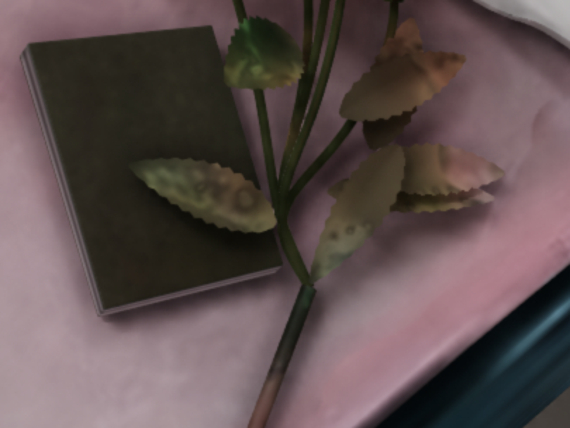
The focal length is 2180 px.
the spot at pixel (362, 103) camera distance:
75 cm
range to the spot at pixel (362, 199):
74 cm
the spot at pixel (362, 103) to the spot at pixel (100, 287) dist:
11 cm
the spot at pixel (133, 121) depth (from camera):
74 cm
range to the spot at pixel (66, 144):
73 cm
